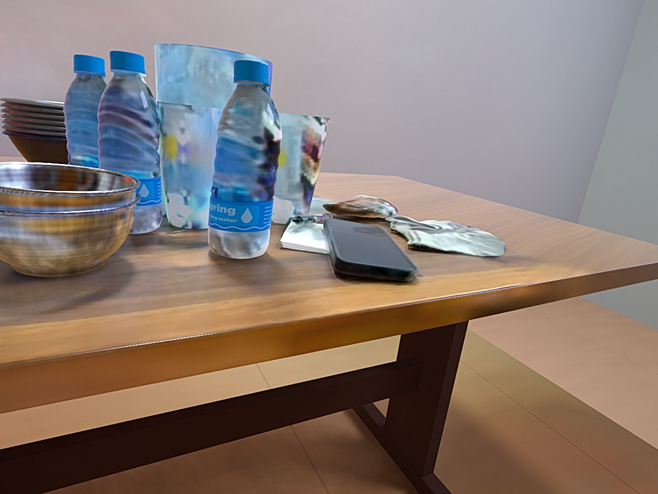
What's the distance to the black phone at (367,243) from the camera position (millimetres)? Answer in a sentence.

The black phone at (367,243) sits about 427 mm away.

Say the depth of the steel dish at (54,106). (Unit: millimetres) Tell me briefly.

Around 620 mm.

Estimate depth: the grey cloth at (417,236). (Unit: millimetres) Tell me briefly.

Depth: 510 mm.

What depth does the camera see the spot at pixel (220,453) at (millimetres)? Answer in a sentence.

I'd say 1072 mm.

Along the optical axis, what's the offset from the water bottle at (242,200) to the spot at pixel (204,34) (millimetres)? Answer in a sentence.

The spot at pixel (204,34) is farther by 896 mm.

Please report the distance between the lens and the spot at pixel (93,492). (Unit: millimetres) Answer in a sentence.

I'd estimate 925 mm.

